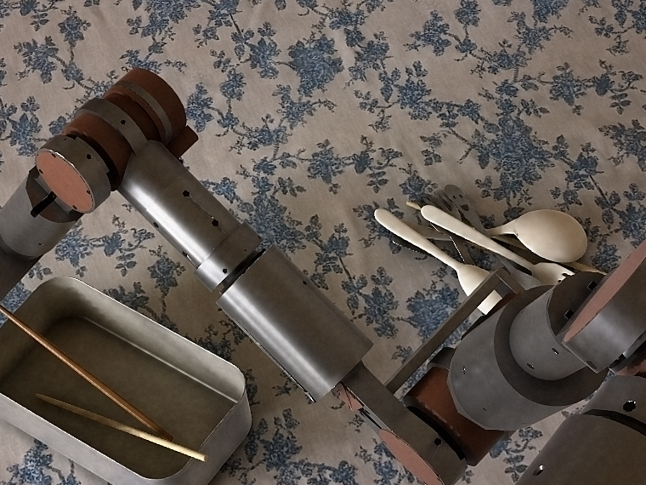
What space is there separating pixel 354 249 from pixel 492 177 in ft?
0.479

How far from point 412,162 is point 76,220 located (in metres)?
0.487

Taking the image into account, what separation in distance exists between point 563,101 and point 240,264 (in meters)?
0.562

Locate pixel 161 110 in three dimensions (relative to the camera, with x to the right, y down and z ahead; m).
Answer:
(-0.111, -0.091, 1.320)

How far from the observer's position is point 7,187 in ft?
5.808

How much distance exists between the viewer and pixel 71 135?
1301 millimetres

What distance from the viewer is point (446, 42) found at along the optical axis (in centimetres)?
183.5

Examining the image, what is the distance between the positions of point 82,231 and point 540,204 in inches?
16.29

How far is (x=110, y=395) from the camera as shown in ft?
5.095

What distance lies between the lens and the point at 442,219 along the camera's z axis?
167.5 cm

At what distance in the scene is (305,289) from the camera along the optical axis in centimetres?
131.1

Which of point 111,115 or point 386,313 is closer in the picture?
point 111,115

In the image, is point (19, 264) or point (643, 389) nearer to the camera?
point (643, 389)

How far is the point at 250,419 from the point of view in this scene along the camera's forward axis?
1.580 m

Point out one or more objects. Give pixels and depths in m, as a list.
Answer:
- white fork [427,212]: 1.681 m
- light chopstick [107,420]: 1.565 m
- brown chopstick [45,341]: 1.560 m
- white spoon [534,230]: 1.657 m

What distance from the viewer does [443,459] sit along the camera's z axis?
130.0cm

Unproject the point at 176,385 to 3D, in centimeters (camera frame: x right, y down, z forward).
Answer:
(-12.4, 12.1, 162.0)

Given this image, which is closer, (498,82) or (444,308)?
(444,308)
